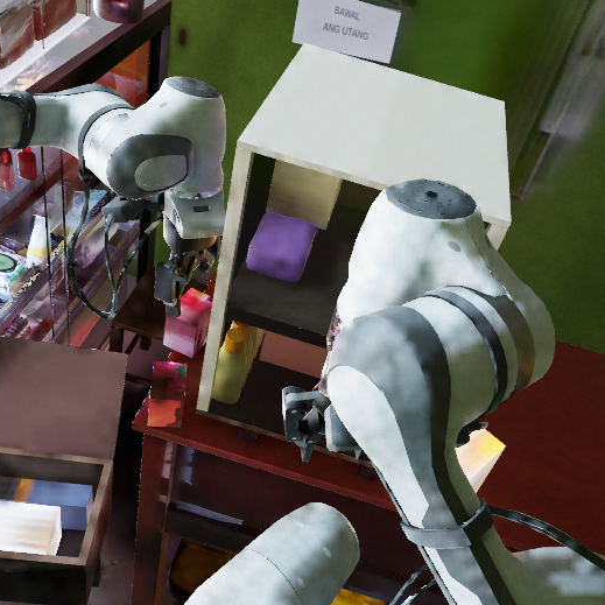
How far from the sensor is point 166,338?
1.047 m

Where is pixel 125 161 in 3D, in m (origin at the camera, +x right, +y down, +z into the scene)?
(-0.205, -0.163, 0.763)

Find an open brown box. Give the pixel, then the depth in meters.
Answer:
(34,374), 1.178 meters

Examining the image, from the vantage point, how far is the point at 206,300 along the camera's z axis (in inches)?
41.50

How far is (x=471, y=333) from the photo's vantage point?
1.428 ft

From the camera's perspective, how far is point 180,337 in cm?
103.2

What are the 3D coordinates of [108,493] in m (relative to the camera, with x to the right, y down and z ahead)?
(-0.361, 0.357, 1.235)

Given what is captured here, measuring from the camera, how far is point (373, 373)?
41.0cm

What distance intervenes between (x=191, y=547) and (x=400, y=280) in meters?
0.895

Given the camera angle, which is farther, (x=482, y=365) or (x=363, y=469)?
(x=363, y=469)

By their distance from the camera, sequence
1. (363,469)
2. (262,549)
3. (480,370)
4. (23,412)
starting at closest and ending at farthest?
(480,370) < (262,549) < (363,469) < (23,412)

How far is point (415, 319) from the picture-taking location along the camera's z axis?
1.408 ft

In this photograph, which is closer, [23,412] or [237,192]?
[237,192]

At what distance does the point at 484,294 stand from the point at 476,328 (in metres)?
0.036

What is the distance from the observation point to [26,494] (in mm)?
1212

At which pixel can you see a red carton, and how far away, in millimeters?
[167, 408], 916 millimeters

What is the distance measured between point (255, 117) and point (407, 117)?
19.2 cm

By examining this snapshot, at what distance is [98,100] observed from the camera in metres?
0.812

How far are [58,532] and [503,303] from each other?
1050 millimetres
